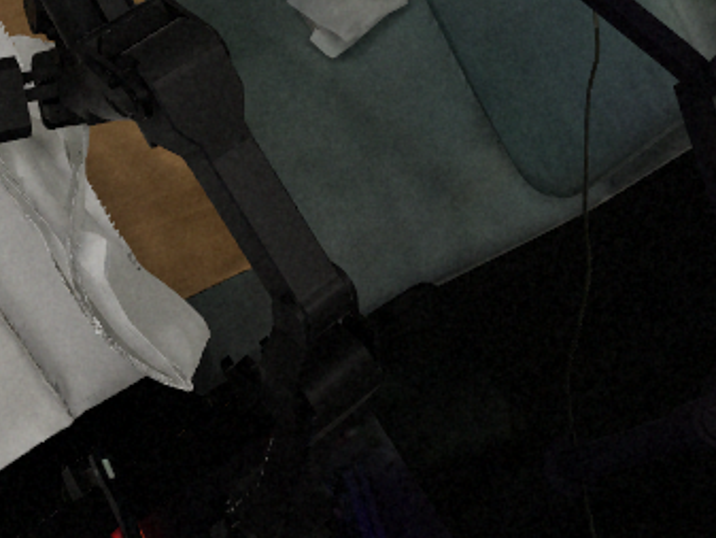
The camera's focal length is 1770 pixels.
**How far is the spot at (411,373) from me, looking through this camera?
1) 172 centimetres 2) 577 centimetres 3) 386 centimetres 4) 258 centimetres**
1)

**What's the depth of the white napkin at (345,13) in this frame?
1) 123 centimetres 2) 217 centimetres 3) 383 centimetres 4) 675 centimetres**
2)

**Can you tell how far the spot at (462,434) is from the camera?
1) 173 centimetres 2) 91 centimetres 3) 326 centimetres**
1)

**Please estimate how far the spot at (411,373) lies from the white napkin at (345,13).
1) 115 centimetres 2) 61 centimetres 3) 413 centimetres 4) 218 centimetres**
2)

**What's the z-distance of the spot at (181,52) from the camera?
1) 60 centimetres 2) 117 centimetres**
2)

